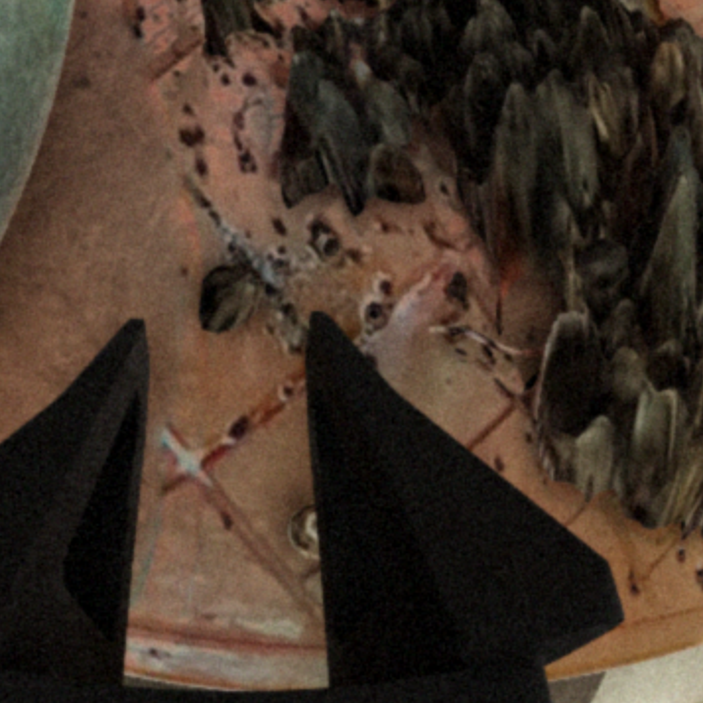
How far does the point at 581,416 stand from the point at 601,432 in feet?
0.04

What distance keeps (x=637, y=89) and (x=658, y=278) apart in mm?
53

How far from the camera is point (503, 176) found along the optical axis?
0.440 feet

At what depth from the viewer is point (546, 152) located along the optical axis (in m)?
0.13

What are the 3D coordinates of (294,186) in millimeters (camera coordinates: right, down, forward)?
(-14, -43, 140)

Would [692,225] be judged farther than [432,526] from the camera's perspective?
Yes

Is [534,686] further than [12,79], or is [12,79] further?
[12,79]

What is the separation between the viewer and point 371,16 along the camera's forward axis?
0.462ft

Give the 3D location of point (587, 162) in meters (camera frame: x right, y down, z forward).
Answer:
(0.068, -0.049, 0.140)

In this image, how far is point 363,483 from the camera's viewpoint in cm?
7.2

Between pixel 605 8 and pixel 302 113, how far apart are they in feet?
0.34

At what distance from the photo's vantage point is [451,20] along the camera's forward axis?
0.14m

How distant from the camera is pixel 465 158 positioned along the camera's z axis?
14.7cm

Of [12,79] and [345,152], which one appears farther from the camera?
[345,152]

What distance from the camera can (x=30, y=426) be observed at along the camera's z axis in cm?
6.6

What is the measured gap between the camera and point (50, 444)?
63mm

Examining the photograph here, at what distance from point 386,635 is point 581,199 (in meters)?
0.13
